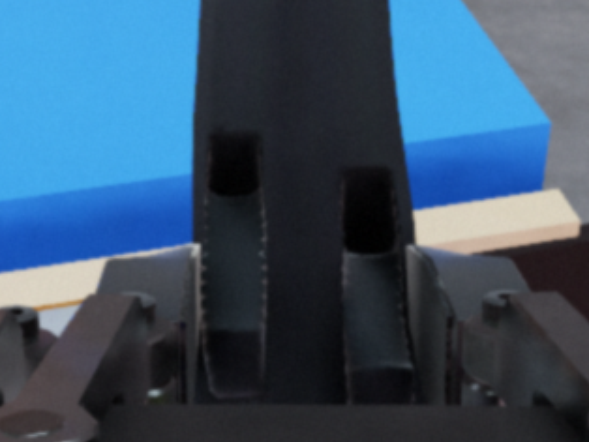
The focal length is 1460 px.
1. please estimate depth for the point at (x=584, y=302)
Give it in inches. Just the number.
34.8
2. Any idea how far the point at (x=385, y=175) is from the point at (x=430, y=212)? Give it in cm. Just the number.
62.8
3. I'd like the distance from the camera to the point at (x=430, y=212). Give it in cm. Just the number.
85.5
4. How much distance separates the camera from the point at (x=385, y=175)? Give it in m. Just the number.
0.231
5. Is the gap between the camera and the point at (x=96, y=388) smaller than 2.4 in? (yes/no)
no
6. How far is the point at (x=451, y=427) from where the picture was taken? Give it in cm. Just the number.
13.8
